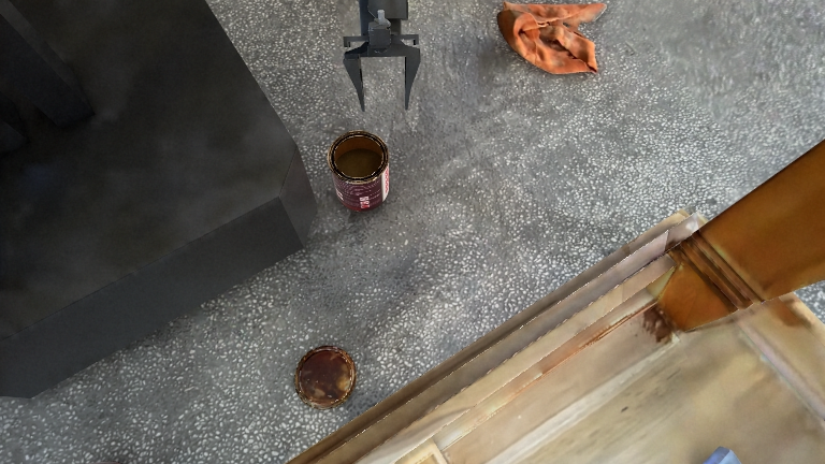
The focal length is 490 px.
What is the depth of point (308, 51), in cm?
111.1
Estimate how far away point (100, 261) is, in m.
0.644
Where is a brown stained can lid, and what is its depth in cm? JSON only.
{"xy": [328, 387], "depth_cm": 83.8}
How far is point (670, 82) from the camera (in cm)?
110.7
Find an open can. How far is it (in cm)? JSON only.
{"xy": [351, 157], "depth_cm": 94.0}
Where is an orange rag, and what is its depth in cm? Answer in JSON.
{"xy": [537, 38], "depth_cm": 112.2}
